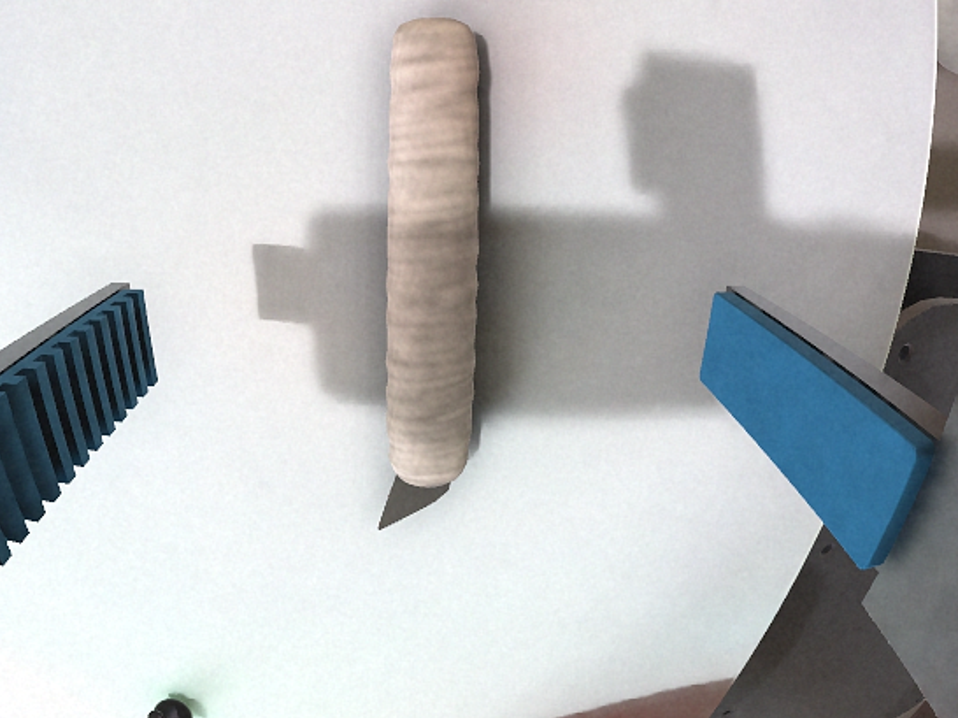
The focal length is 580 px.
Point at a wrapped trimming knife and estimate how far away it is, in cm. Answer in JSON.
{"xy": [441, 376], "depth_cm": 11.6}
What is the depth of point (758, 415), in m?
0.069
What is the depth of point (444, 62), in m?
0.096
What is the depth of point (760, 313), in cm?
7.3
